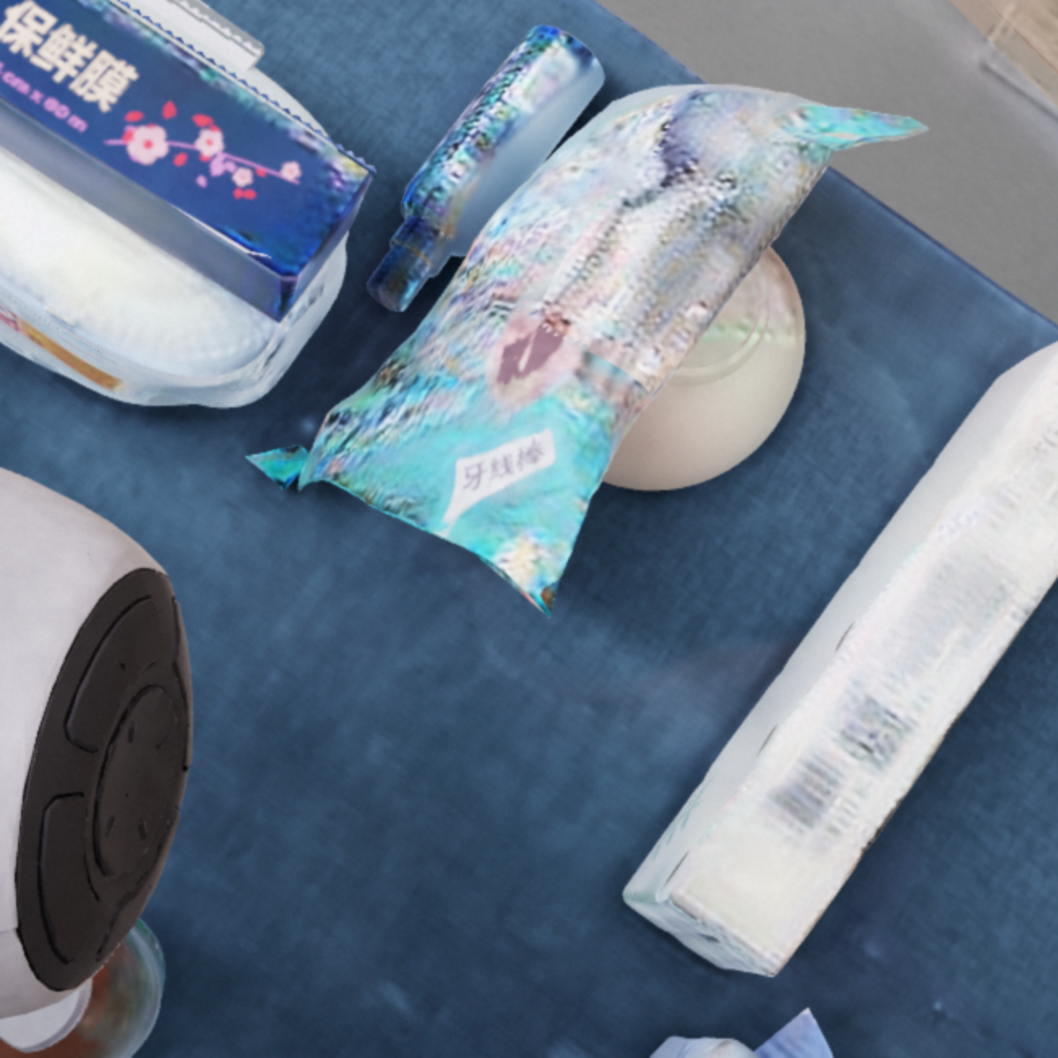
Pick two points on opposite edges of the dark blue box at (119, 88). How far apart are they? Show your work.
Real size ≈ 5.9 cm
Opposite edges: (57, 183), (158, 32)
Apparent size = √((158 - 57)² + (183 - 32)²) = 182 px
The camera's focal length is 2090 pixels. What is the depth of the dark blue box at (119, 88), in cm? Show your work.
Depth = focal length × real size / apparent size = 2090 × 5.9 / 182 = 67.8 cm
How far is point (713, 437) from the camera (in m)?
0.794
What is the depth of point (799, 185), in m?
0.733
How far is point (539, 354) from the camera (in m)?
0.705
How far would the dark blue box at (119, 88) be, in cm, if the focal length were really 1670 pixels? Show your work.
Depth = focal length × real size / apparent size = 1670 × 5.9 / 182 = 54.1 cm
